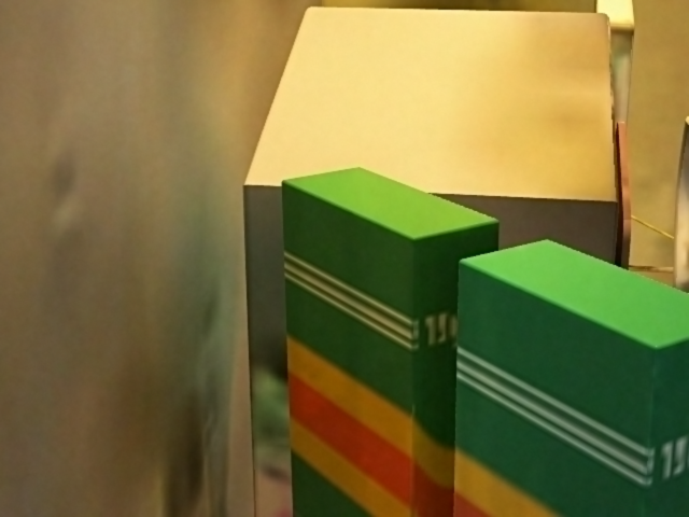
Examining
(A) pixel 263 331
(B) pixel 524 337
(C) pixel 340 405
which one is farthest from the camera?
(A) pixel 263 331

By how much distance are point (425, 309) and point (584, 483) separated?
0.248 ft

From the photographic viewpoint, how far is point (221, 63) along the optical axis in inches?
19.64

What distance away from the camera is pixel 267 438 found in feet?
1.626

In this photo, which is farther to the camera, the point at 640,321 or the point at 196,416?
the point at 196,416

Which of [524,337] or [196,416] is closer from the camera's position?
[524,337]

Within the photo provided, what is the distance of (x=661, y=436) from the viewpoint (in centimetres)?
25.9

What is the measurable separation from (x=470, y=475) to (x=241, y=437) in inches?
10.31

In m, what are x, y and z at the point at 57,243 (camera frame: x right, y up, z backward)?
(-0.084, 0.004, -0.334)

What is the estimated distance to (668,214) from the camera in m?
1.129

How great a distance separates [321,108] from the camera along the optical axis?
50.1 centimetres

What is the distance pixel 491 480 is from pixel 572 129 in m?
0.208

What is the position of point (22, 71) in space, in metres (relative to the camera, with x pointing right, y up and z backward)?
(-0.086, 0.050, -0.306)

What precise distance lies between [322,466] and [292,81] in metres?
0.195

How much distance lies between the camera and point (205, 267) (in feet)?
1.602

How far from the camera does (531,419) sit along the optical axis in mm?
292

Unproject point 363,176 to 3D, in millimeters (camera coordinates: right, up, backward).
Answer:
(6, 28, -388)

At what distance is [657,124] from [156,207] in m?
0.783

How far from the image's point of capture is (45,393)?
1.084 feet

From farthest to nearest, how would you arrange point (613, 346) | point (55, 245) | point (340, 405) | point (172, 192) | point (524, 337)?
1. point (172, 192)
2. point (340, 405)
3. point (55, 245)
4. point (524, 337)
5. point (613, 346)

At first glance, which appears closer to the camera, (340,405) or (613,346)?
(613,346)

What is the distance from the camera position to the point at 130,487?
0.407 m

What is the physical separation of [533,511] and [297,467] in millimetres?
135
